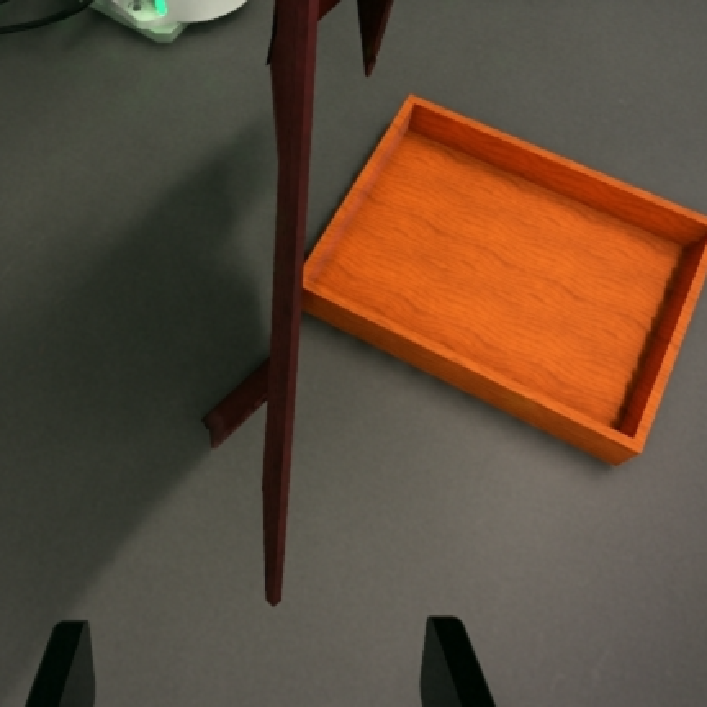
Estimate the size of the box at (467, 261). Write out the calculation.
Physical size ≈ 28.9 cm
Endpoints: (339, 208), (678, 348)
Apparent size = √((678 − 339)² + (348 − 208)²) = 367 px
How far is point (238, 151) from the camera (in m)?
0.672
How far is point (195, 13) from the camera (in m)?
0.708
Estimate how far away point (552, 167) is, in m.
0.622
